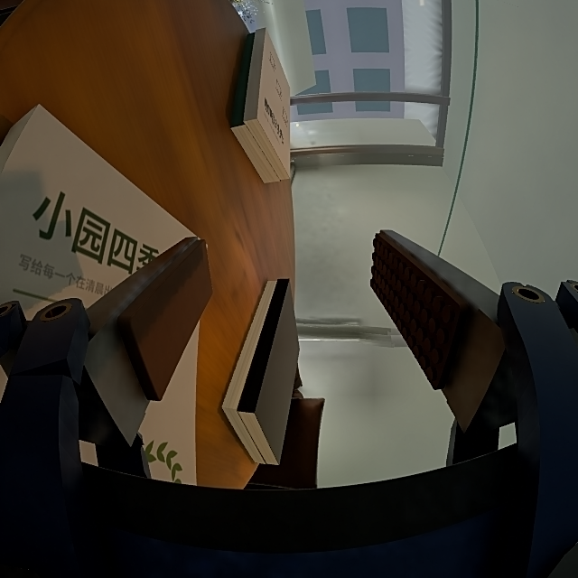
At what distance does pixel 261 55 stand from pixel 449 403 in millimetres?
421

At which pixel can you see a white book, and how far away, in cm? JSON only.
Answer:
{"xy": [274, 116], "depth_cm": 33.9}

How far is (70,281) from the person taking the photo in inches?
3.36

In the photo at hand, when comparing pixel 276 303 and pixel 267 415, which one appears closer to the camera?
pixel 267 415

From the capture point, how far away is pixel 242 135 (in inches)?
12.13

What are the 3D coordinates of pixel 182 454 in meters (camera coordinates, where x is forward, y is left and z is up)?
(0.152, 0.068, -0.106)

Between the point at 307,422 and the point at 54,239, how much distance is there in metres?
1.31

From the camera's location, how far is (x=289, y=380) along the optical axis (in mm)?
440

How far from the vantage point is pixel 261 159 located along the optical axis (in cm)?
36.3

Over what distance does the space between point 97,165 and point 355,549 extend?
13.6cm

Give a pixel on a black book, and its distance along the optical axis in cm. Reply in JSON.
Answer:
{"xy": [275, 359], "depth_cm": 34.9}

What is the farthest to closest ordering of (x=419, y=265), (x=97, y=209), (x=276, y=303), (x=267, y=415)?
(x=276, y=303) > (x=267, y=415) > (x=97, y=209) > (x=419, y=265)

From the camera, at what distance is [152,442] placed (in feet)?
0.41

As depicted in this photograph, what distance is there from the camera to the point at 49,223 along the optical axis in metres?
0.07

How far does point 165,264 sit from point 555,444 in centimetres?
7.6

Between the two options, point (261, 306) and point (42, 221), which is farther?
point (261, 306)

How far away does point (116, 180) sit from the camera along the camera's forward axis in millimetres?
106

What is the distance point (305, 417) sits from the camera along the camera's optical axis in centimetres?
122.4

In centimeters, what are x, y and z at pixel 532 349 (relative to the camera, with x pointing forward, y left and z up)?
(2.2, -2.6, -0.7)
